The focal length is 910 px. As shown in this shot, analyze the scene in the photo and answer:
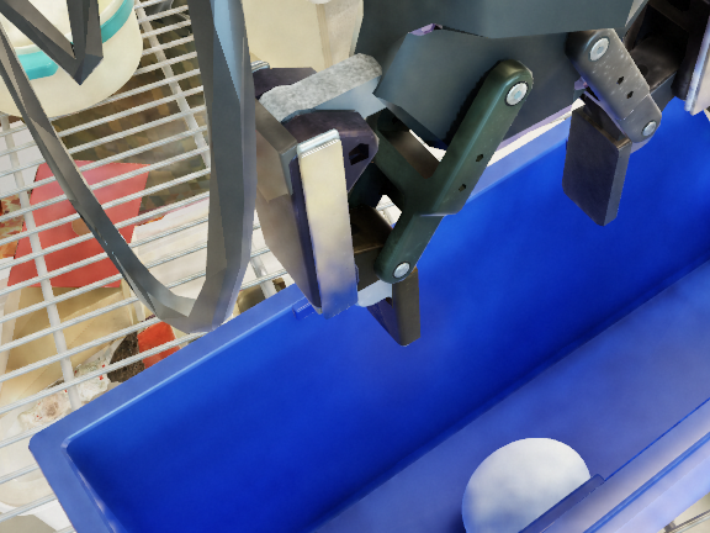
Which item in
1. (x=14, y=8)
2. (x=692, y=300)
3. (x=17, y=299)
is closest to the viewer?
(x=14, y=8)

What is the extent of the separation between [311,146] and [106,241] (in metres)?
0.045

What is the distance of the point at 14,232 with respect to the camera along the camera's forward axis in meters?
1.090

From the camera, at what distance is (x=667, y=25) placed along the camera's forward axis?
0.265 m

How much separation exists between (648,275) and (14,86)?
34.3 centimetres

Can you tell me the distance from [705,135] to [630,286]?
8.3cm

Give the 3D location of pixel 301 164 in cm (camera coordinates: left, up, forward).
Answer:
(1.1, 2.1, 18.7)

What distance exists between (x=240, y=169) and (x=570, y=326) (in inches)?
14.31

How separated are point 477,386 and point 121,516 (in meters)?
0.171

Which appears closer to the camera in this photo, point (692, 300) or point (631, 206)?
point (631, 206)

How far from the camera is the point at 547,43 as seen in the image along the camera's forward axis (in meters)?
0.213

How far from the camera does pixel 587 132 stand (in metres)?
0.280

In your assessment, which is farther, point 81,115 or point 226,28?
point 81,115

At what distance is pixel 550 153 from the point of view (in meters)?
0.355

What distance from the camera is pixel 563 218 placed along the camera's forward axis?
38.6 cm

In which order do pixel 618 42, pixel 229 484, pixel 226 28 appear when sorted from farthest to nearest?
pixel 229 484 → pixel 618 42 → pixel 226 28

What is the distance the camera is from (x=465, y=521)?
14.46 inches

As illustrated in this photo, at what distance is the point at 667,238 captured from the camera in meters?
0.445

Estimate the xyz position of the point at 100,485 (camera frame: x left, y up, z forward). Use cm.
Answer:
(8.6, -7.4, 31.1)

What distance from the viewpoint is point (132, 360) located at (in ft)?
1.567

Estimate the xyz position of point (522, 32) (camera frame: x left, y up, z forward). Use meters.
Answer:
(-0.033, 0.046, 0.178)

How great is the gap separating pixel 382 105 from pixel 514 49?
3.3 centimetres

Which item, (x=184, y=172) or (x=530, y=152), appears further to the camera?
(x=184, y=172)
